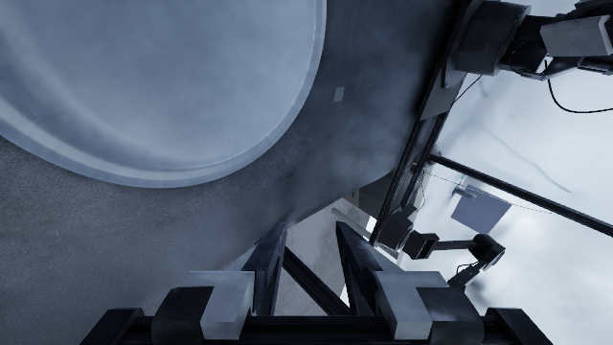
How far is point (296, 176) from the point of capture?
35.1 centimetres

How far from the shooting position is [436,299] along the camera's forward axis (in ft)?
0.27

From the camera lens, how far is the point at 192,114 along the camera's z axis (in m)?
0.18

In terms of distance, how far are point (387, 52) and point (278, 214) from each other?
29.7 centimetres

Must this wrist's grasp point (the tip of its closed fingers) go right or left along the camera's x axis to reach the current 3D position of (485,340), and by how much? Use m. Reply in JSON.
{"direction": "right", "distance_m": 0.055}

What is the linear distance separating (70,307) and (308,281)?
0.25m

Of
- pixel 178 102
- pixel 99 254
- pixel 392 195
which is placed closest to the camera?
pixel 178 102

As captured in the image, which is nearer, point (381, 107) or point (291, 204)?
point (291, 204)

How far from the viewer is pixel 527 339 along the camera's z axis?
76mm

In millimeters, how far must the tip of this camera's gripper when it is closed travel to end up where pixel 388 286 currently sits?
87

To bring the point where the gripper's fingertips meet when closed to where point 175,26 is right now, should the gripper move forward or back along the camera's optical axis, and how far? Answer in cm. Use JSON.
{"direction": "back", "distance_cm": 1.8}

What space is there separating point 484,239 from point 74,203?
38.75 inches

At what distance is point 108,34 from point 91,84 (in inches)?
1.15

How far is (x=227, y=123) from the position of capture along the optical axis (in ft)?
0.68

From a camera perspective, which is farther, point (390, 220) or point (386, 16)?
point (390, 220)

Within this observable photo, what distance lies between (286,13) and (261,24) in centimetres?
2.7

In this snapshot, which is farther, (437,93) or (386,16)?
(437,93)

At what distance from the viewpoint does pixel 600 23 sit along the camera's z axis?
0.17 meters

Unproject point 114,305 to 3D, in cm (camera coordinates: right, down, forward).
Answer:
(-18.8, 13.0, 23.6)

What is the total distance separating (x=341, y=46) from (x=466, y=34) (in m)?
0.34

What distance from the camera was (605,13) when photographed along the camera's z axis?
179 mm

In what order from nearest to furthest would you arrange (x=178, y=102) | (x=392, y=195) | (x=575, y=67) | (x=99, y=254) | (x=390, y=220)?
(x=178, y=102), (x=99, y=254), (x=575, y=67), (x=392, y=195), (x=390, y=220)

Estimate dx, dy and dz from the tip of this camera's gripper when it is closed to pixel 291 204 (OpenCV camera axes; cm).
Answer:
(-2.7, 1.1, 20.7)

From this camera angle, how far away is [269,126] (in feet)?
0.81

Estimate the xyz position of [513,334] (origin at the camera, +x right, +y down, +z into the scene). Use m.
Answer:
(0.067, 0.053, 0.078)

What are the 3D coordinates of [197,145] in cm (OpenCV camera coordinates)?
(-8.9, -2.2, 19.9)

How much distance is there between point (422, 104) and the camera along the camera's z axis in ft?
1.74
